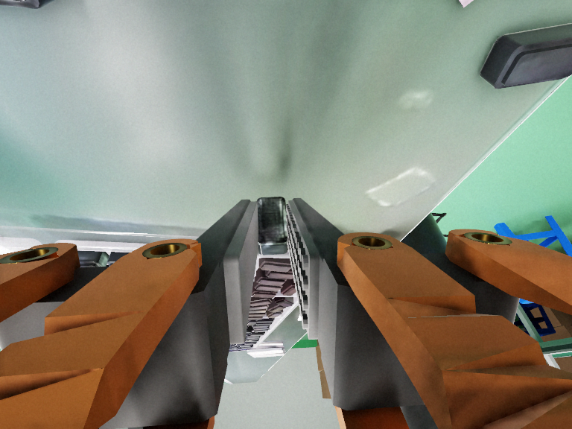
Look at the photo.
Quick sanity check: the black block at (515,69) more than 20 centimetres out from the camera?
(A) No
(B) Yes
(A)
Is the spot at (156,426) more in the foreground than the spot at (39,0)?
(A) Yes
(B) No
(A)
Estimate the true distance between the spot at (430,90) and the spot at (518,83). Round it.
3 centimetres
